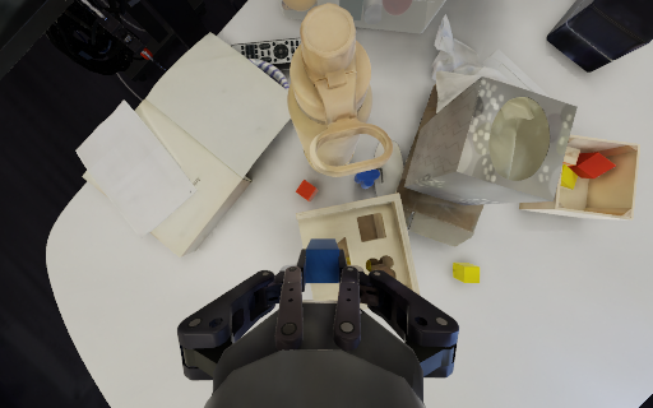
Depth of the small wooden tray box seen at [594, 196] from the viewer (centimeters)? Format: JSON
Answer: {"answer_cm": 37.0}
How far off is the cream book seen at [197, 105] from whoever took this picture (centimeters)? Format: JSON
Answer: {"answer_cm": 35.4}
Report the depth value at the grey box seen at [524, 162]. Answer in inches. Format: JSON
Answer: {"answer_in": 8.2}
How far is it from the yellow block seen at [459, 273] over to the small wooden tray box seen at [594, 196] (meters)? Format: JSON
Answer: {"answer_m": 0.302}
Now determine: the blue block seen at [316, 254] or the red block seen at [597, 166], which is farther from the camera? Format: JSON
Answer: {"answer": "red block"}
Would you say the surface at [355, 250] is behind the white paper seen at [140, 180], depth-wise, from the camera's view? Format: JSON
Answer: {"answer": false}
